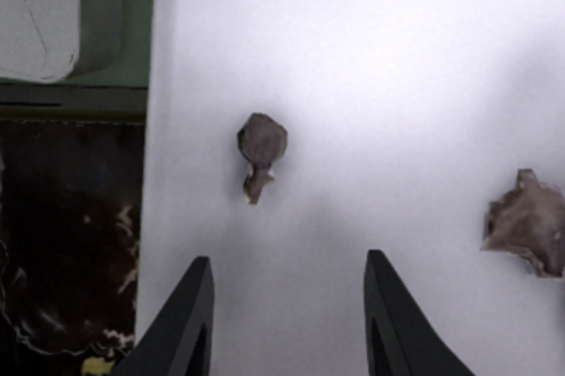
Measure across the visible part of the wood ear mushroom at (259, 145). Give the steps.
Real size ≈ 2.5 cm
Opposite edges: (243, 191), (269, 117)
Size in the image = √((269 - 243)² + (191 - 117)²) = 78 px
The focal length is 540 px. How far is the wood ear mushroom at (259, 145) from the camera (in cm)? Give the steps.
Distance = focal length · real size / size in the image = 540 · 2.5 / 78 = 17.3 cm
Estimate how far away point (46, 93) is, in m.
0.843
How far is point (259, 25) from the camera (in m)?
0.163
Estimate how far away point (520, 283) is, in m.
0.191
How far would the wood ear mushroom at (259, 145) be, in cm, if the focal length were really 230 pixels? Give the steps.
Distance = focal length · real size / size in the image = 230 · 2.5 / 78 = 7.4 cm
